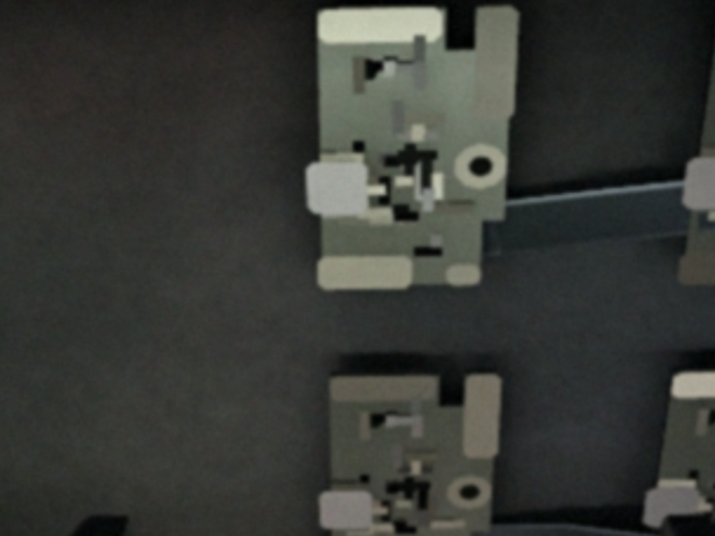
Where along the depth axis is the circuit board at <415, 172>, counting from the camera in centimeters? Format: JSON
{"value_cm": 17.6}
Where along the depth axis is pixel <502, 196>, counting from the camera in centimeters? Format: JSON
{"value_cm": 17.9}
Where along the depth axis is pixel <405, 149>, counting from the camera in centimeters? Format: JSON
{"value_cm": 17.4}
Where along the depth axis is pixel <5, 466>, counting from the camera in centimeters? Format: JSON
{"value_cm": 20.8}
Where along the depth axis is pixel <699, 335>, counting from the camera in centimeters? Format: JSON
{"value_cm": 19.5}
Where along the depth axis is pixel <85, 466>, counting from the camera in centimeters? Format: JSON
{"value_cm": 20.8}
